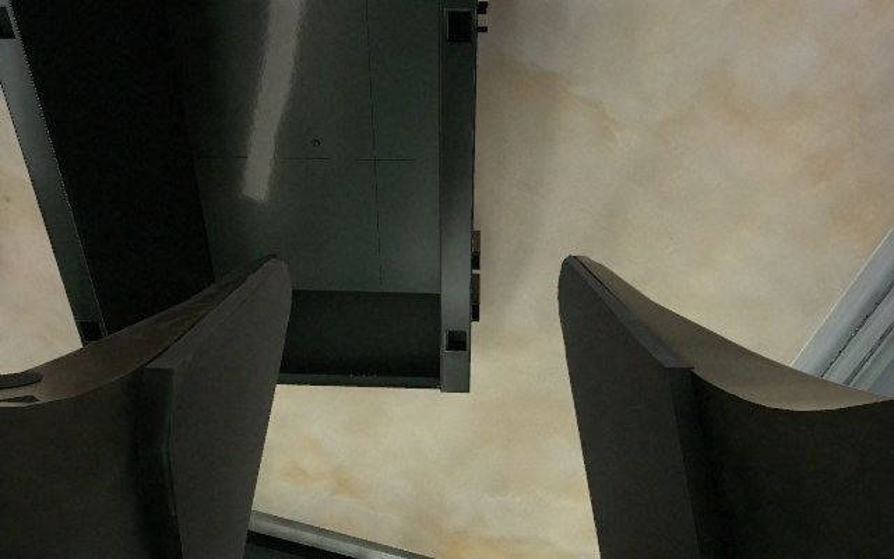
How far would my fingertips travel in a straight line to get to the spot at pixel (x=60, y=210)? Use cm. Answer in JSON.
=> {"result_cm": 11}
At what distance from the camera does the spot at pixel (x=840, y=164) appear? Use cm. Answer in JSON.
=> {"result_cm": 25}
left or right of the jaws: the spot at pixel (x=840, y=164)
Answer in JSON.
=> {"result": "right"}
What's the sideways correction so the jaws line up with the spot at pixel (x=125, y=263)? Use cm. Answer in JSON. Count right as positive.
=> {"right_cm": -10}
